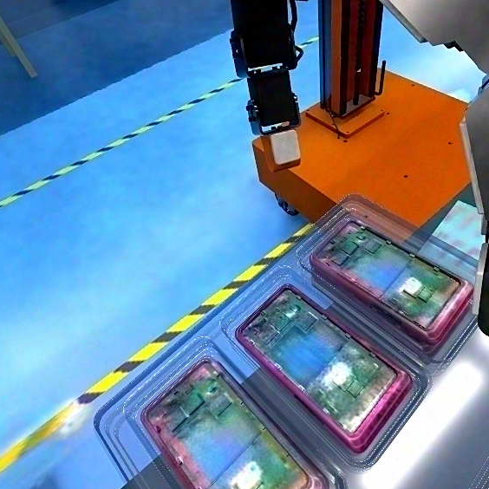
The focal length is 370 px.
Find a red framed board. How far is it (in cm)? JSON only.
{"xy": [365, 252], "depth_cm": 32.0}
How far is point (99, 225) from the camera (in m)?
1.437
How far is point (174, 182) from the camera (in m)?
1.546
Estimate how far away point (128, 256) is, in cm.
132.6
